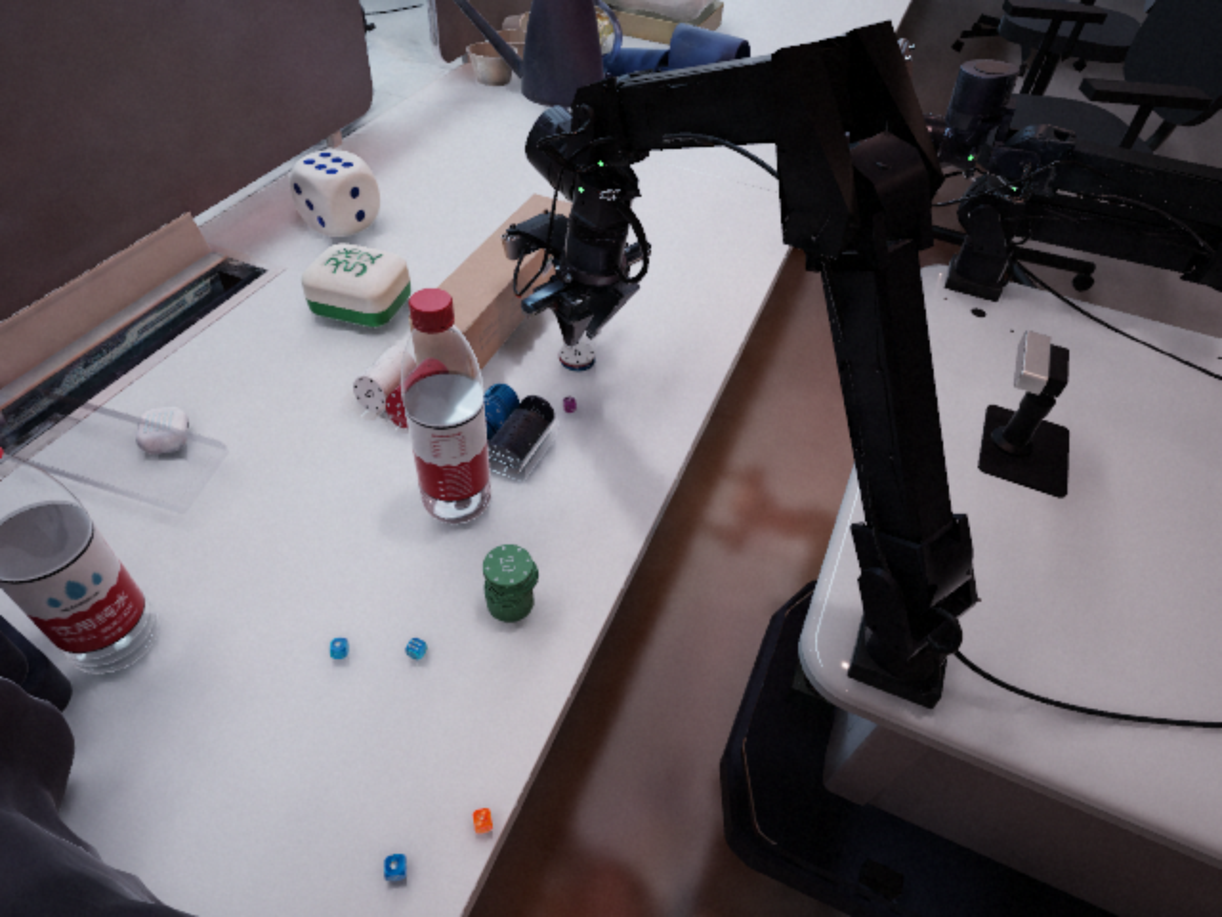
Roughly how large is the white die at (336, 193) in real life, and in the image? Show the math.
True size: about 11.1 cm
Endpoints: (290, 193), (379, 193)
Size in pixels = 379 - 290 = 89 px
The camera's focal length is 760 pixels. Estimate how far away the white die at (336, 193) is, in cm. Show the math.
Distance = focal length * true size / size in pixels = 760 * 11.1 / 89 = 94.8 cm
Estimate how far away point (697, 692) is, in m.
1.380
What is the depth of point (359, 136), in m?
1.184
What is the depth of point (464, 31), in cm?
136.9
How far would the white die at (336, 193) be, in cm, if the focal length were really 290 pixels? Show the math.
Distance = focal length * true size / size in pixels = 290 * 11.1 / 89 = 36.2 cm
